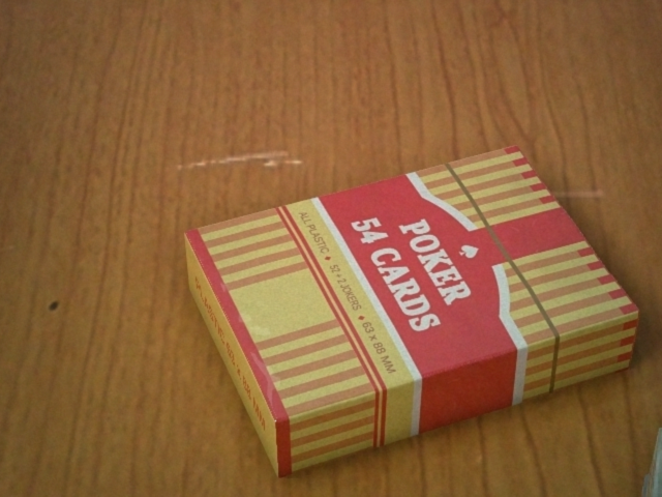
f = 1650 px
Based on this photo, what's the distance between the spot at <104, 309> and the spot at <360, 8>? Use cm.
approx. 14.3 cm

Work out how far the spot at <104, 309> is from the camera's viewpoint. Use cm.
approx. 41.3 cm

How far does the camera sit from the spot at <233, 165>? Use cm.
approx. 45.3 cm

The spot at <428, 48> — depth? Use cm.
approx. 49.0 cm

